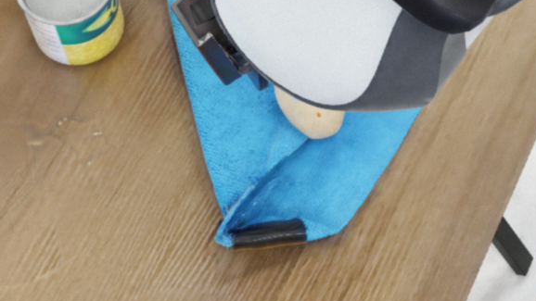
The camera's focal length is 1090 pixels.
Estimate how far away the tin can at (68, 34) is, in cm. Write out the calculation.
Real span ≈ 6.2 cm
Endpoints: (37, 43), (124, 19)
Span in the image = √((124 − 37)² + (43 − 19)²) = 90 px
Distance from the camera = focal length × real span / span in the image = 1090 × 6.2 / 90 = 75.1 cm
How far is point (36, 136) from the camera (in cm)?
73.7
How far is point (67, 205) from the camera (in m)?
0.72
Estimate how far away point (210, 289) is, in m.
0.69
